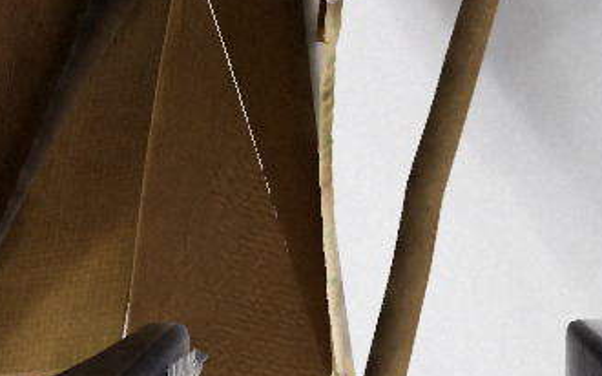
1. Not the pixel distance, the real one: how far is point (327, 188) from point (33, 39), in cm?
22.7
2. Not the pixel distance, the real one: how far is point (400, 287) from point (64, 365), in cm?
10.8
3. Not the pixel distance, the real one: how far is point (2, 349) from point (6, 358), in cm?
0.3
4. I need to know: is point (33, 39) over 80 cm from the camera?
Nope
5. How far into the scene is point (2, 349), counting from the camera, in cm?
37.0
